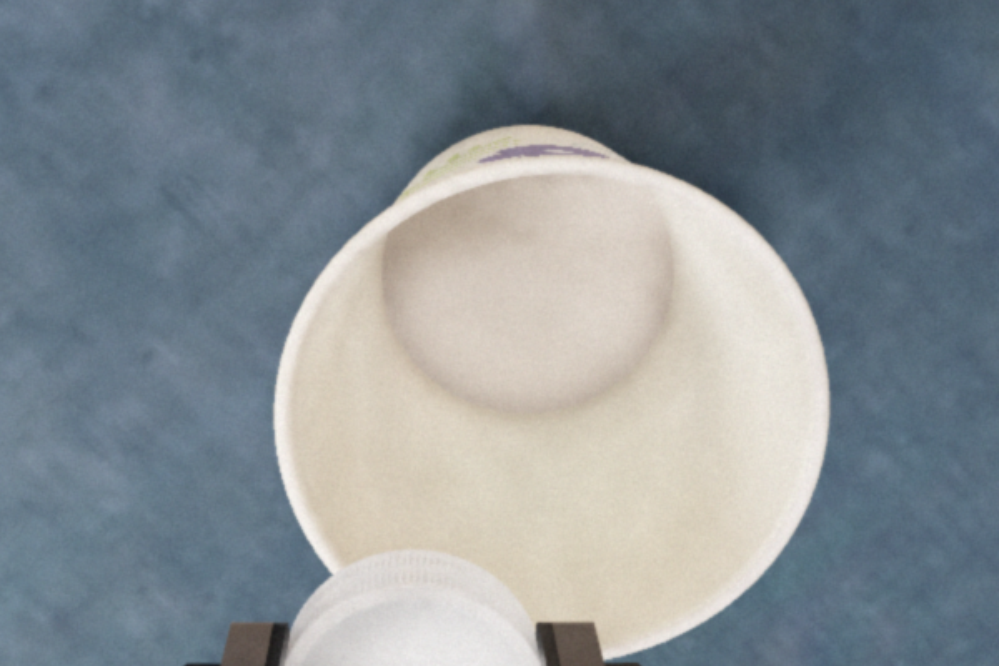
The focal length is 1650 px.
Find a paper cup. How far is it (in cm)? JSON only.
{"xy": [563, 432], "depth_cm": 29.6}
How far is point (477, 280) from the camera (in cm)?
29.9
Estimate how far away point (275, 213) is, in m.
0.30
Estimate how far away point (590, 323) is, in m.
0.30
